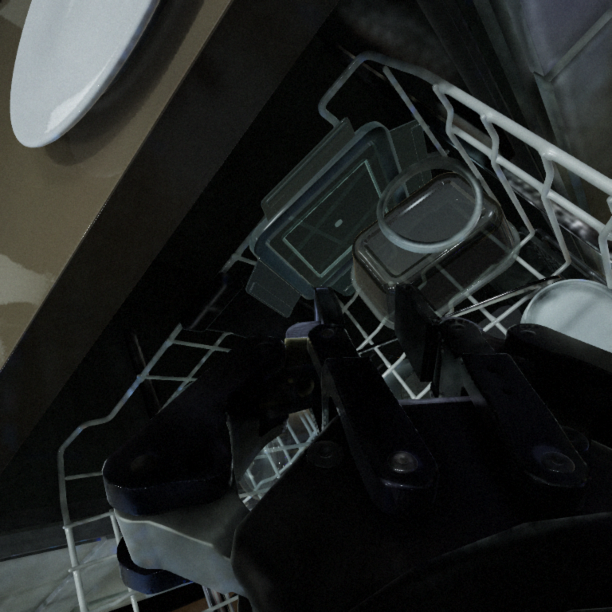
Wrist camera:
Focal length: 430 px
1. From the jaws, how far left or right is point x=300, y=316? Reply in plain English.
For the fingers to line up with point x=300, y=316, the hand should shift 1 cm left.
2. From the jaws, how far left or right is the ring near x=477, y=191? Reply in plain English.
For the fingers to line up with the ring, the hand should shift 13 cm right.
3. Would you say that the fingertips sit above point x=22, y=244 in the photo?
No.
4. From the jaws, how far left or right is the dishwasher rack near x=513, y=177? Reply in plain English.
For the fingers to line up with the dishwasher rack near x=513, y=177, the hand should shift 16 cm right.
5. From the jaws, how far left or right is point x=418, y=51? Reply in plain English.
For the fingers to line up with point x=418, y=51, the hand should shift 10 cm right.
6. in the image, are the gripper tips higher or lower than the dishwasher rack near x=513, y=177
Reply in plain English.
The gripper tips are lower in the image.
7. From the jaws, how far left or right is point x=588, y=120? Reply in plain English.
For the fingers to line up with point x=588, y=120, the hand should shift 22 cm right.
